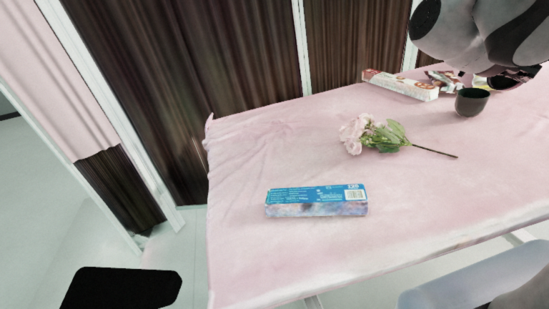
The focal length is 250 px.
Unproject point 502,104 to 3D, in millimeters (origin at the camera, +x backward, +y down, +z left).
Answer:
(-759, -152, -696)

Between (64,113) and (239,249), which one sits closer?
(239,249)

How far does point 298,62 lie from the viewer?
3.198ft

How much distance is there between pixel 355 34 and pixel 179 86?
0.762m

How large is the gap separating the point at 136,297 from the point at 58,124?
0.710 m

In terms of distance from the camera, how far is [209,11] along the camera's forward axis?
87.9 centimetres

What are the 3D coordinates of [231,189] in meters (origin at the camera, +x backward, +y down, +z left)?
(-0.651, 0.091, 0.112)

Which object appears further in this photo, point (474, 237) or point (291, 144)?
point (291, 144)

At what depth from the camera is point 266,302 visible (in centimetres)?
41.7

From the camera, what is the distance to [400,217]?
500mm

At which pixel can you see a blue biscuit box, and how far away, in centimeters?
[302, 201], 51.9 centimeters

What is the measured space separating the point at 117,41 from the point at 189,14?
0.302 metres

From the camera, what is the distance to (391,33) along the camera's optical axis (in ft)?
3.495

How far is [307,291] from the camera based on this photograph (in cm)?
42.5

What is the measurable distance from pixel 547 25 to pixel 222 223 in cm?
60.8

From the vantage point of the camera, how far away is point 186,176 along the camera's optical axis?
51.99 inches

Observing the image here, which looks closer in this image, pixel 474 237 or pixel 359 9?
pixel 474 237

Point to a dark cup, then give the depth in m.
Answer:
(472,105), 0.696 m

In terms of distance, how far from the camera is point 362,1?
0.961 meters
